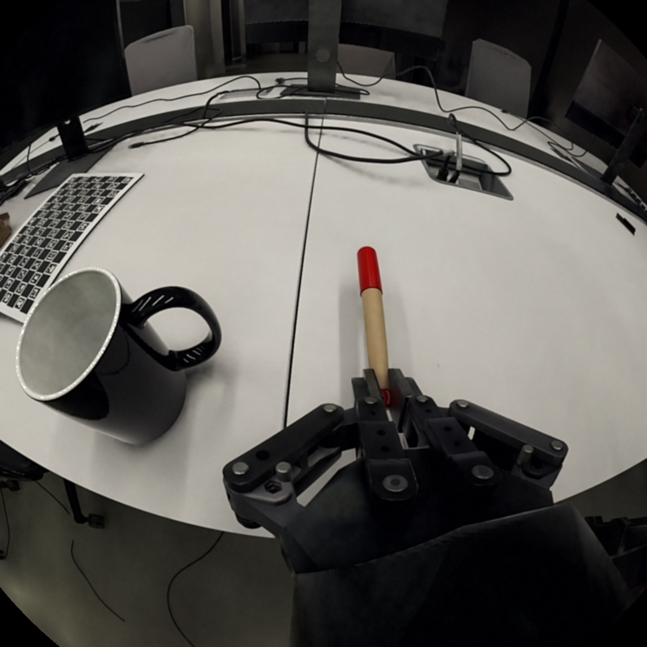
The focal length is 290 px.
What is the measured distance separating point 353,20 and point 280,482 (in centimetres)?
96.1

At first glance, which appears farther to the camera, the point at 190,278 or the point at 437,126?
the point at 437,126

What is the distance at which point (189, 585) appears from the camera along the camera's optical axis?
1.830ft

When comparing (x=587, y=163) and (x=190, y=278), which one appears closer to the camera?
(x=190, y=278)

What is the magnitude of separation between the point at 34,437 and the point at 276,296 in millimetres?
268

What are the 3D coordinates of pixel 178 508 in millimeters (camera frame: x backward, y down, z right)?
(-145, 122, -95)

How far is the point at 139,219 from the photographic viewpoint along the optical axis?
0.984 ft

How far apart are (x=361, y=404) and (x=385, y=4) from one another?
3.019 ft

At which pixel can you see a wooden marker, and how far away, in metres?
(373,317), 0.183 metres

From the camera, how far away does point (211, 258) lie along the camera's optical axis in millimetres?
263

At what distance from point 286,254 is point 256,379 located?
0.418 ft

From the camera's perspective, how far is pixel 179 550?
2.042ft

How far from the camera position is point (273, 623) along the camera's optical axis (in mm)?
516

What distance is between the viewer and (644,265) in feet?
1.178

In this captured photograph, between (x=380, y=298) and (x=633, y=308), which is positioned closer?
(x=380, y=298)

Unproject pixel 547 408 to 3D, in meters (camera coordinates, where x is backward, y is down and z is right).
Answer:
(-0.192, 0.074, 0.197)

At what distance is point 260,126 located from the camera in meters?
0.473

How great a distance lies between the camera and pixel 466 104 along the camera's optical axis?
0.836 metres

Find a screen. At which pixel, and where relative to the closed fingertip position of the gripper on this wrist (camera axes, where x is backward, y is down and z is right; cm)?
[572,114], offset (-34.5, -73.1, 79.9)

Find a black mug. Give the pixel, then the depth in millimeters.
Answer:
[99,325], 162 millimeters
